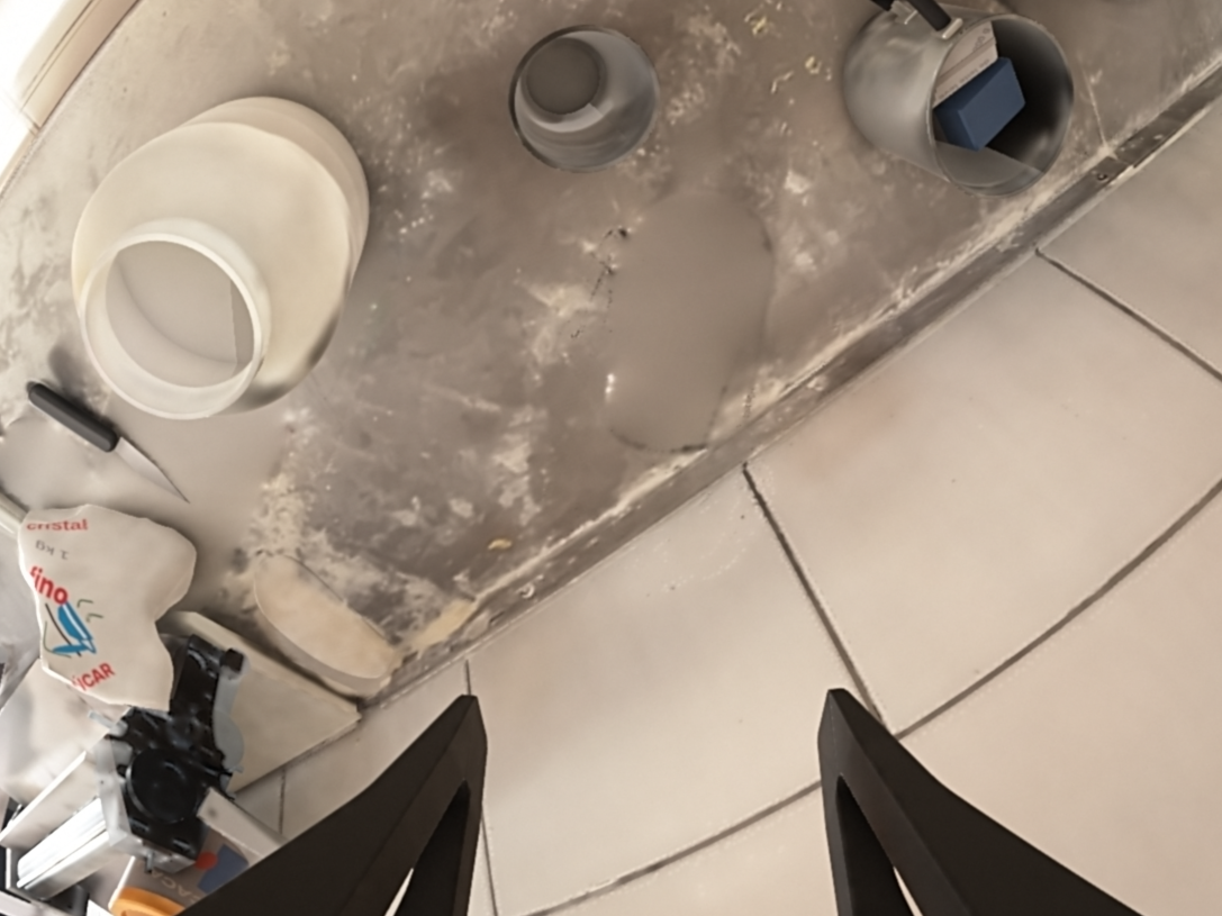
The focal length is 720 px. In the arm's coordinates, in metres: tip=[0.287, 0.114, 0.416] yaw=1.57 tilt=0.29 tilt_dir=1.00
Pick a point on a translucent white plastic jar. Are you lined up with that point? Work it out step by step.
Translucent white plastic jar: at (170, 324)
Spot straight below the gripper: (503, 153)
Gap right in the picture ≈ -0.216 m
Gap up in the picture ≈ -0.050 m
Picture right, in the arm's axes = (cos(yaw), sin(yaw)) = (cos(1.57), sin(1.57)) = (0.001, 1.000)
Picture up, in the arm's axes = (-sin(yaw), cos(yaw)) = (-1.000, 0.001)
Move = gap right × picture right + gap up × picture up = -0.216 × (0.001, 1.000) + (-0.050) × (-1.000, 0.001) = (0.050, -0.216) m
Target = tip + move = (0.287, 0.114) + (0.050, -0.216) = (0.337, -0.102) m
Length of the move = √(0.050² + (-0.216)²) = 0.222 m
Lined up (within 0.02 m)? 0.222 ≥ 0.02, so no
